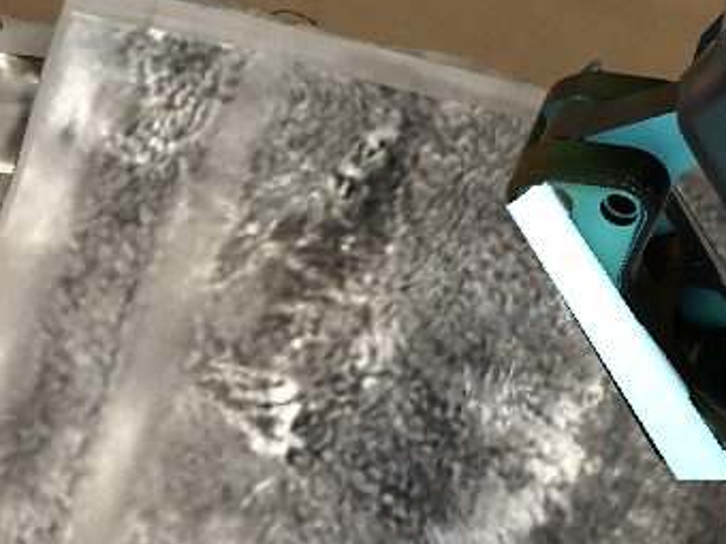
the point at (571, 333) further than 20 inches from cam yes
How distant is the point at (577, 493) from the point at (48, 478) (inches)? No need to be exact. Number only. 3
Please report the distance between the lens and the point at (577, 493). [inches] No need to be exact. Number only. 28
